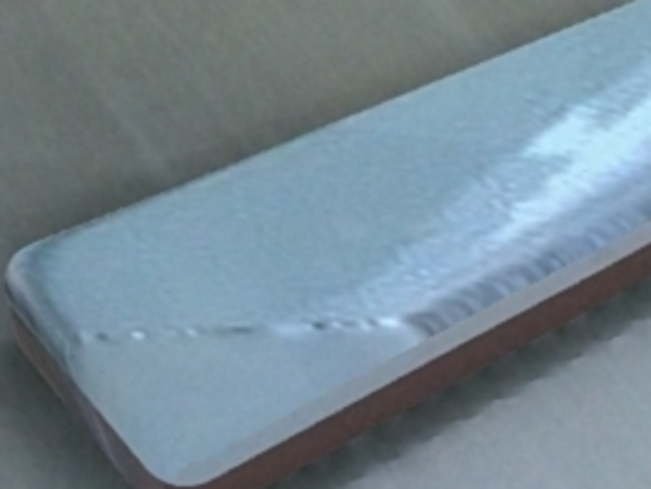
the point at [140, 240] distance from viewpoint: 0.317 m
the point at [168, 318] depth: 0.307 m
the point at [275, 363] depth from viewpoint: 0.303 m
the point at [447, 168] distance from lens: 0.335 m
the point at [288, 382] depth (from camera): 0.301 m
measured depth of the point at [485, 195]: 0.331 m
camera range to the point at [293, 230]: 0.322 m
